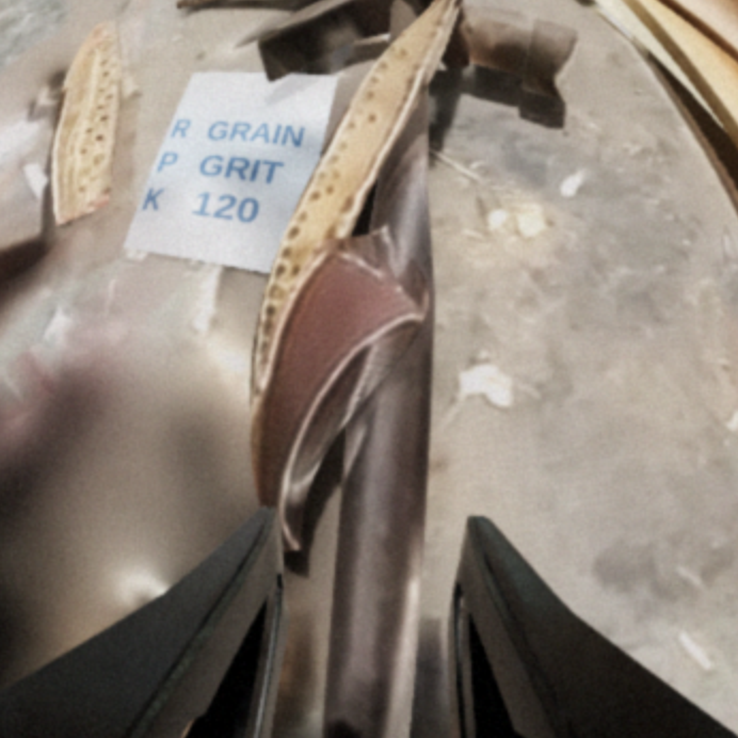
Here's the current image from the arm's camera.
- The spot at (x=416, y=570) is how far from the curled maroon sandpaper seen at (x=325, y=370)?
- 6.1 cm
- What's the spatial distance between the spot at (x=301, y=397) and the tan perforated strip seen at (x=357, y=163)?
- 7.6 cm
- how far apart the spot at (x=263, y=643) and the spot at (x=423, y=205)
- 13.7 cm
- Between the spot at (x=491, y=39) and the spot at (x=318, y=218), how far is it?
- 11.1 cm
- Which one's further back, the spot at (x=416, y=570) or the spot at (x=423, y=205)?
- the spot at (x=423, y=205)
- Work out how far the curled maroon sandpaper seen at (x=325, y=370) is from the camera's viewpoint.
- 15.2 cm
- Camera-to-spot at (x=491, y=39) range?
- 19.2 cm
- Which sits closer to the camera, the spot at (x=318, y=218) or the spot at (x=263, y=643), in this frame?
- the spot at (x=263, y=643)
